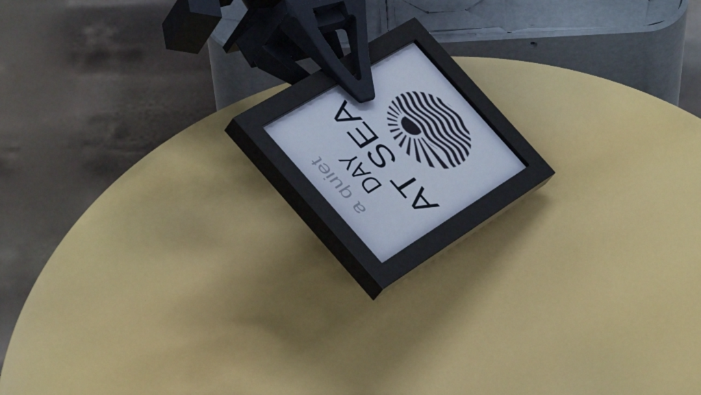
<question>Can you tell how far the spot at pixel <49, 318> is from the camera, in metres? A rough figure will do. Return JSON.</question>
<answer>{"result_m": 1.7}</answer>
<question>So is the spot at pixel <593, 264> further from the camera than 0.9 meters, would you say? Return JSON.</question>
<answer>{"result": true}</answer>
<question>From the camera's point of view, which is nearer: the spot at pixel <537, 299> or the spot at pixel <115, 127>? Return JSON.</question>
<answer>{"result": "spot at pixel <537, 299>"}</answer>
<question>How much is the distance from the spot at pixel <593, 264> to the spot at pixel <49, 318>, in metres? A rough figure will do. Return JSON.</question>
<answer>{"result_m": 0.4}</answer>
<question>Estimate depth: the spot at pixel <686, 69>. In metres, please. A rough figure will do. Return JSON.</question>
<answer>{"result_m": 2.7}</answer>
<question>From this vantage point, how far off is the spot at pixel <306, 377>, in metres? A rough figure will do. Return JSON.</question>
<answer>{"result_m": 1.6}</answer>
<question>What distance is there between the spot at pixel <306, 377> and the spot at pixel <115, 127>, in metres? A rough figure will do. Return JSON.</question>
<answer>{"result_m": 1.1}</answer>
